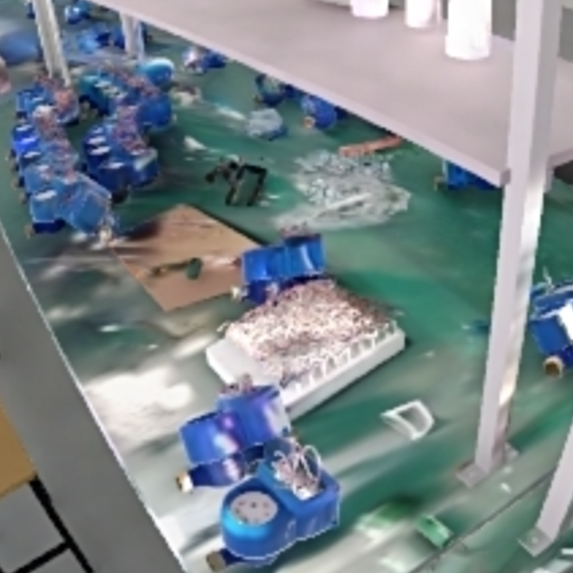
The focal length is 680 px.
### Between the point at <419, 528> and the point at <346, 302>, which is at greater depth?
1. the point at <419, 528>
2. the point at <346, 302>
2

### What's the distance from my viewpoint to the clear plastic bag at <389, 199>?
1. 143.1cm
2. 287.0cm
1

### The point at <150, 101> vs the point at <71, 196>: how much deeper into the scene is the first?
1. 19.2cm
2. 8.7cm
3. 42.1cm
3

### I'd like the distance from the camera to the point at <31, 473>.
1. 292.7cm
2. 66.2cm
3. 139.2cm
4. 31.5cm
3

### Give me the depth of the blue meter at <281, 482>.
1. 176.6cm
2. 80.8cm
2

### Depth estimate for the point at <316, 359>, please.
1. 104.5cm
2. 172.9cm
1

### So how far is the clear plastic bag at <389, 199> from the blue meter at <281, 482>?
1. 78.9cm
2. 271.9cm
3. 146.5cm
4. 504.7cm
1

